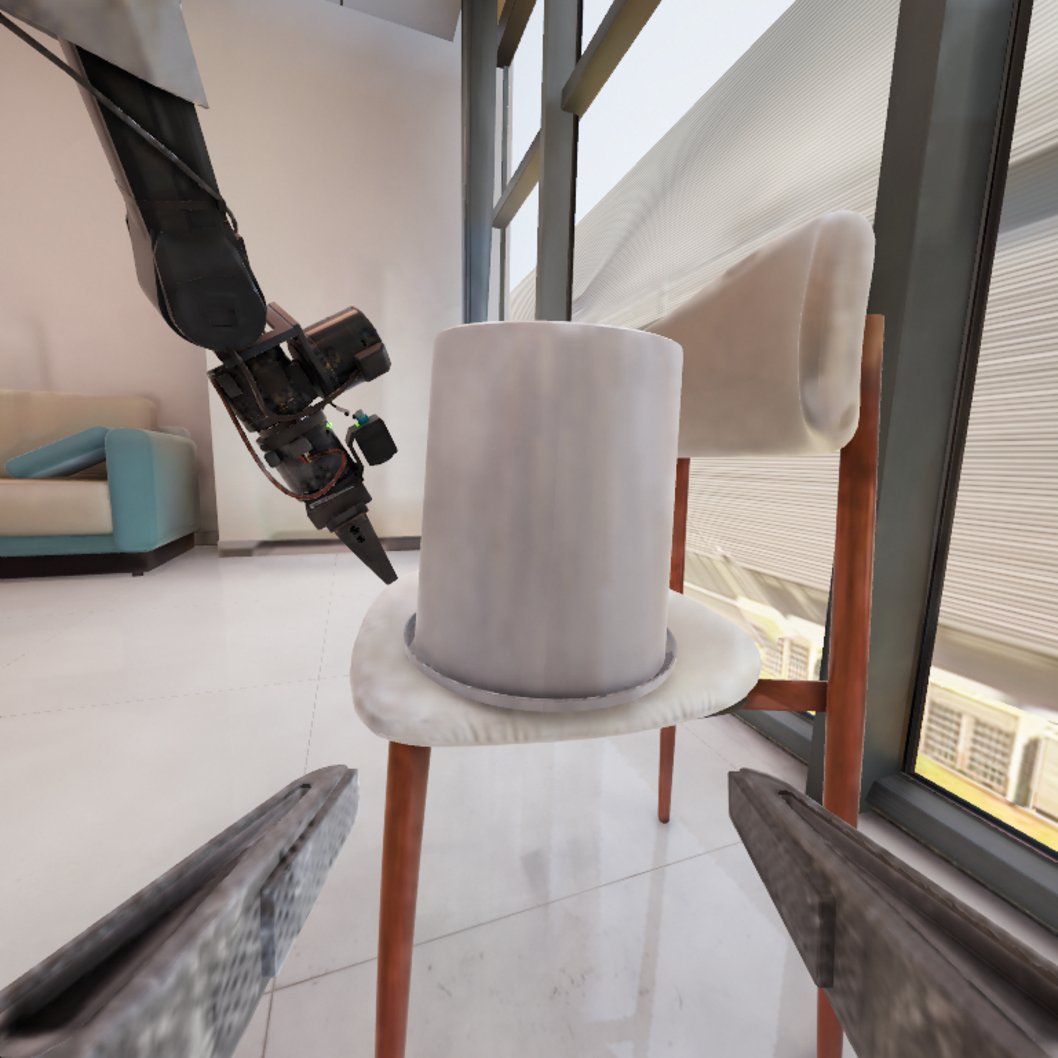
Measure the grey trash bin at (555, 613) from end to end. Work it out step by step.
Actual size: about 23.7 cm
Endpoints: (539, 710), (546, 321)
Size in pixels = sqrt((546 - 539)^2 + (710 - 321)^2) = 389 px
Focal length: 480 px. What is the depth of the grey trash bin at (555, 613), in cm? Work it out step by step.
Depth = focal length * actual size / size in pixels = 480 * 23.7 / 389 = 29.2 cm
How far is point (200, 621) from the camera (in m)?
1.671
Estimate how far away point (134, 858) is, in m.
0.697
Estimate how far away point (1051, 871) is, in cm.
65.3
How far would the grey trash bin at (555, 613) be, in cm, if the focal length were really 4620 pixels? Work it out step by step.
Depth = focal length * actual size / size in pixels = 4620 * 23.7 / 389 = 281.5 cm
